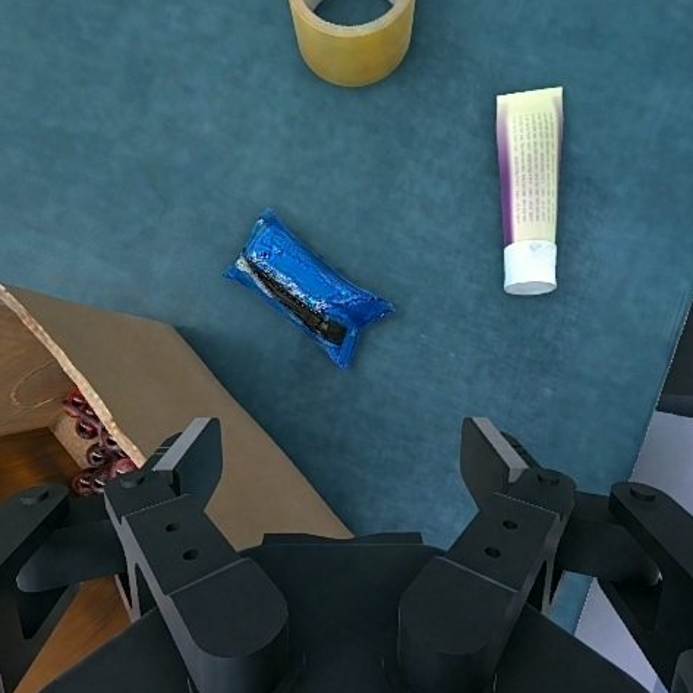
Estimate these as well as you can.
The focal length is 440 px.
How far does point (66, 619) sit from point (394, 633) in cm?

26.7

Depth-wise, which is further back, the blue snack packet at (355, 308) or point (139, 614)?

blue snack packet at (355, 308)

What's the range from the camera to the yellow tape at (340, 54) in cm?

31.0

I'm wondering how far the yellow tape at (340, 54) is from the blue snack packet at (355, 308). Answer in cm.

18.1

